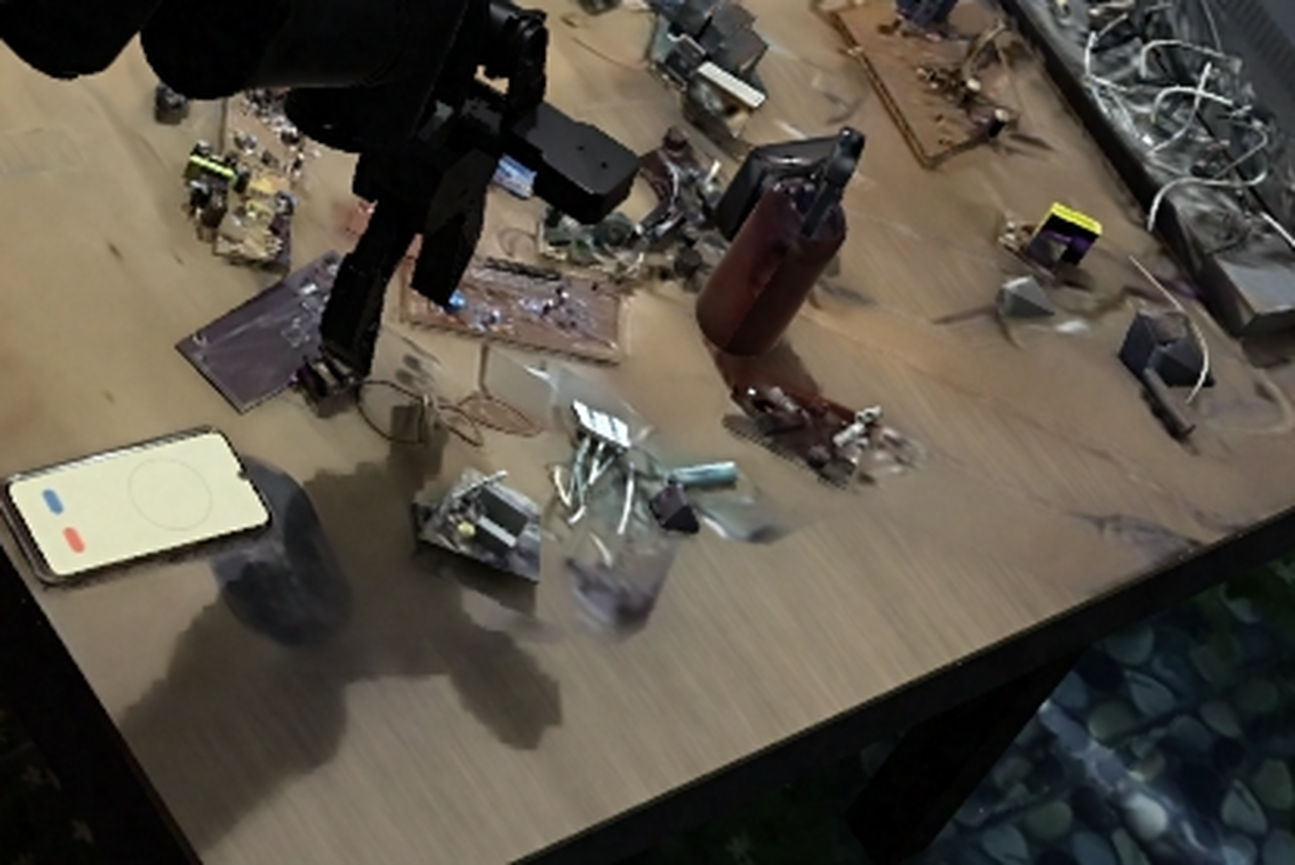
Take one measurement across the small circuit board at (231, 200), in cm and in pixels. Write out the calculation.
Physical span ~ 6.9 cm
Edges: (190, 194), (292, 211)
Span in pixels = sqrt((292 - 190)**2 + (211 - 194)**2) = 103 px
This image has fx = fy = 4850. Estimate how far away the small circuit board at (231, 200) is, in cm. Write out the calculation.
Distance from the camera = focal length * physical span / span in pixels = 4850 * 6.9 / 103 = 324.9 cm
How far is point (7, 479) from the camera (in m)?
2.923
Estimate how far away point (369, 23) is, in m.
2.686
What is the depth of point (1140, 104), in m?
3.467
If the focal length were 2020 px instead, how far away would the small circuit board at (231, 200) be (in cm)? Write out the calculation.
Distance from the camera = focal length * physical span / span in pixels = 2020 * 6.9 / 103 = 135.3 cm
